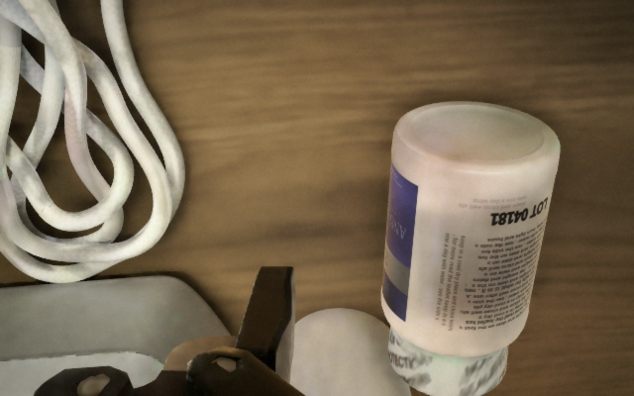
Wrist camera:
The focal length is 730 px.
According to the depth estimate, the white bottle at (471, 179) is 18.6 centimetres from the camera.
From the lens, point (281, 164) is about 23.9 centimetres away.
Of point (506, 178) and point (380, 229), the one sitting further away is point (380, 229).
